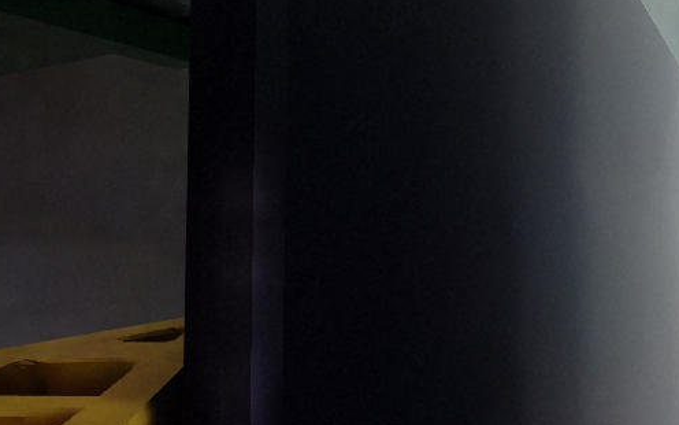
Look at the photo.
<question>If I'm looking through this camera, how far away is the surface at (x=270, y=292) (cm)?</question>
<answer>The camera is 4.6 centimeters from the surface at (x=270, y=292).</answer>
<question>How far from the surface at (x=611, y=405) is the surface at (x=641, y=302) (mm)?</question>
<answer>It comes to 39 millimeters.</answer>
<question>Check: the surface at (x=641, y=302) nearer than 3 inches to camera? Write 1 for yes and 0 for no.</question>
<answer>0</answer>
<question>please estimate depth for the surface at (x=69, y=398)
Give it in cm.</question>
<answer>The camera is 4.6 centimeters from the surface at (x=69, y=398).</answer>
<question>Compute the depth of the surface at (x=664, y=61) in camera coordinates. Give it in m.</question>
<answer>About 0.198 meters from the camera.</answer>
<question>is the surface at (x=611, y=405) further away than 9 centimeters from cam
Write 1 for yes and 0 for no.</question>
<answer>1</answer>
